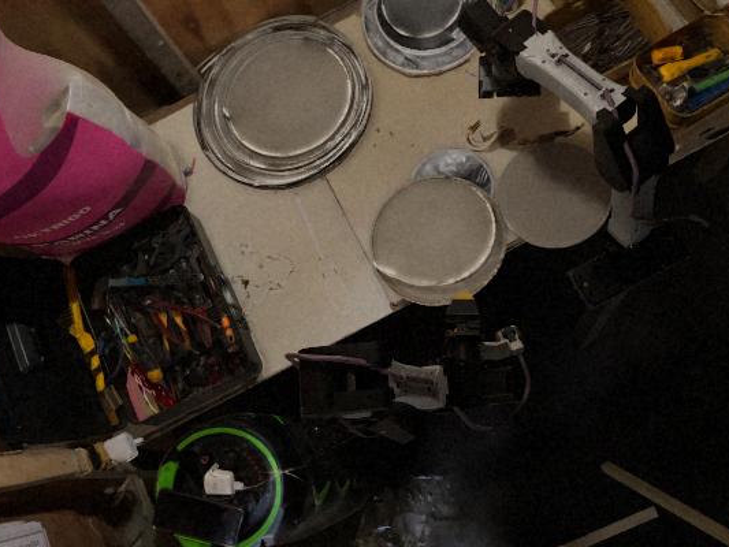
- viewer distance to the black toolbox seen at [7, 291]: 4.7 ft.
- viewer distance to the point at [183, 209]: 5.1 ft.
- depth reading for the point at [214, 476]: 4.7 ft.
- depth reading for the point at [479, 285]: 4.8 ft.
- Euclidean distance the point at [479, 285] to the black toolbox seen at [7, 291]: 2.8 ft.
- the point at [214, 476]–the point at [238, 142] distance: 2.2 ft.
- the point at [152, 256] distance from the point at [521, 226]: 2.4 ft.
